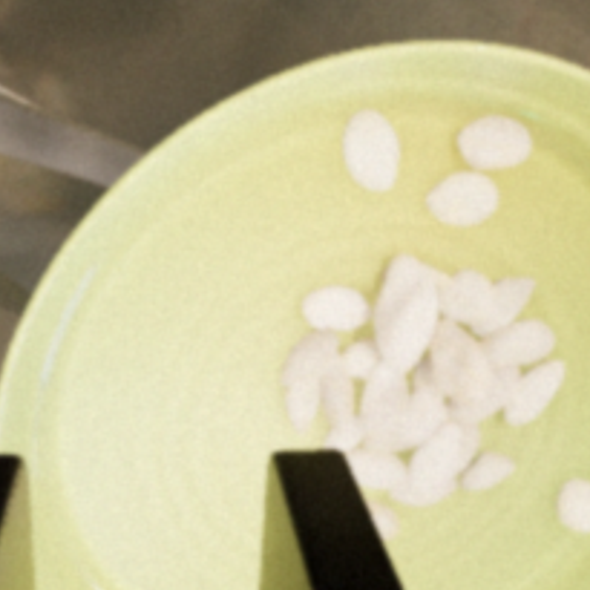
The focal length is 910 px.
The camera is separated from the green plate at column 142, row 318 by 20.9 cm.
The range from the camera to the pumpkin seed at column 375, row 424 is 23.1 cm.
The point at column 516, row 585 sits 26.8 cm from the camera.
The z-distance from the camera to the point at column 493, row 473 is 24.8 cm.
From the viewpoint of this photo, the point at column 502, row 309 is 23.1 cm away.
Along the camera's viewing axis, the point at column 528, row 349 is 23.7 cm out.
